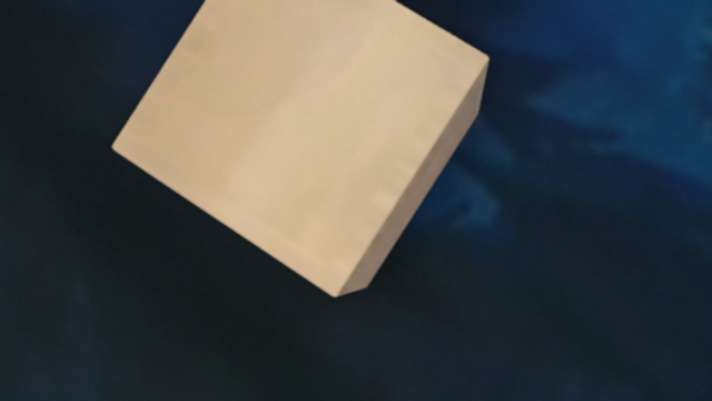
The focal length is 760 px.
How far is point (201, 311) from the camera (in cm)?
21.7
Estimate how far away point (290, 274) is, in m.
0.215
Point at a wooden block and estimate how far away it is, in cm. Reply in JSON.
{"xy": [294, 156], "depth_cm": 15.8}
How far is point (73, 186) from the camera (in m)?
0.225
